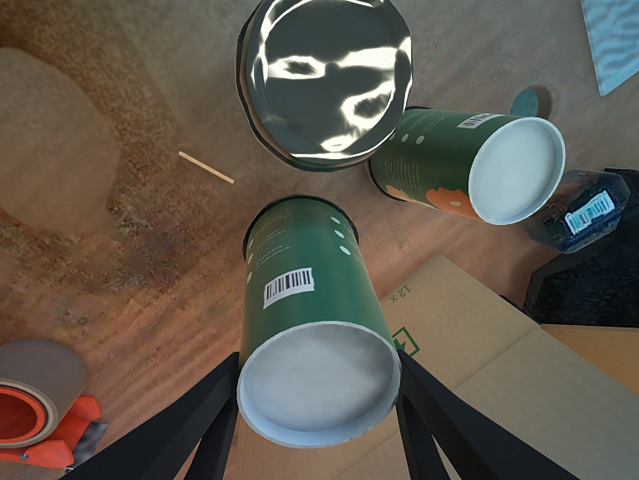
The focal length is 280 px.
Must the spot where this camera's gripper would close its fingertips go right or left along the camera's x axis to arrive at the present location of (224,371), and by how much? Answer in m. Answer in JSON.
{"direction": "left", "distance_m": 0.029}

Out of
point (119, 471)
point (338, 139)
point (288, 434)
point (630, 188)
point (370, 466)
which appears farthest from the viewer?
point (630, 188)

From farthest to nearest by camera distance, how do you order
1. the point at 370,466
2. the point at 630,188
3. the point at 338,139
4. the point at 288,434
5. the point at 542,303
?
1. the point at 542,303
2. the point at 630,188
3. the point at 370,466
4. the point at 338,139
5. the point at 288,434

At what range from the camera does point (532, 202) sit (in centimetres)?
16.0

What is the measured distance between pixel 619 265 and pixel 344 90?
0.350 meters

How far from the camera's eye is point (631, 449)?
134mm

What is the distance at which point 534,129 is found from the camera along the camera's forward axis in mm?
144

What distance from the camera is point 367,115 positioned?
0.410ft

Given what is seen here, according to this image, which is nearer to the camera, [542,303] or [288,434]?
[288,434]

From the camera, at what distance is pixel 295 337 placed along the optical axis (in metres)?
0.089

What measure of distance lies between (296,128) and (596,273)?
14.06 inches

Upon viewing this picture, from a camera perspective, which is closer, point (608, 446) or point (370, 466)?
point (608, 446)

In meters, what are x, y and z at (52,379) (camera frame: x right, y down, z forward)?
(-0.258, 0.135, 0.268)

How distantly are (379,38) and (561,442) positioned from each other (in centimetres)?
22.5

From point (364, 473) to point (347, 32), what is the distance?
0.286 meters

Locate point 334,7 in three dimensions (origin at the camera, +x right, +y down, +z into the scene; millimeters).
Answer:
(6, -91, 108)

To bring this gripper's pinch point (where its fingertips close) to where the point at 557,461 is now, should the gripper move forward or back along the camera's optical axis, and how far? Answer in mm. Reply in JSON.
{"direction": "forward", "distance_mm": 42}

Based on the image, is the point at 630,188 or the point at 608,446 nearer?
the point at 608,446

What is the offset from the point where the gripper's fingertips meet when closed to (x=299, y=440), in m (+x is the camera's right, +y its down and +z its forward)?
(-0.006, 0.026, -0.005)

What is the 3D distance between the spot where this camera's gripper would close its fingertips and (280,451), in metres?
0.257

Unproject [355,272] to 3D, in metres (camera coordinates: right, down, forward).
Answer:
(0.015, 0.014, 0.116)

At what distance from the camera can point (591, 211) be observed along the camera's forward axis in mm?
284

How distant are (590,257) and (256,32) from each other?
386 millimetres

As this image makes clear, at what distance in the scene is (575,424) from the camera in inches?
6.02

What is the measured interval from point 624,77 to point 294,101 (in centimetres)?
37.9

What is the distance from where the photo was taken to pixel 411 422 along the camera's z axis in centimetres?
8.8

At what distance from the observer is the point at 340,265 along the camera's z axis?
4.51 inches
